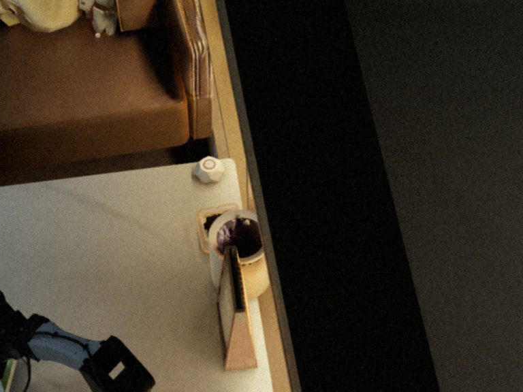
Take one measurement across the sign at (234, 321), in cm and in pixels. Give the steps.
Physical span ≈ 25.5 cm
Opposite edges: (224, 252), (241, 369)
Span in the image = √((241 - 224)² + (369 - 252)²) = 118 px
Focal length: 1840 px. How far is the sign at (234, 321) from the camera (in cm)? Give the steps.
Distance = focal length × physical span / span in the image = 1840 × 25.5 / 118 = 397.6 cm
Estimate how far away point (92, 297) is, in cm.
392.7
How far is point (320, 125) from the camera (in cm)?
362.8
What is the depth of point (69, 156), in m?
4.705
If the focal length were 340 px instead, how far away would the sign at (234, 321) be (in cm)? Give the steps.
Distance = focal length × physical span / span in the image = 340 × 25.5 / 118 = 73.5 cm
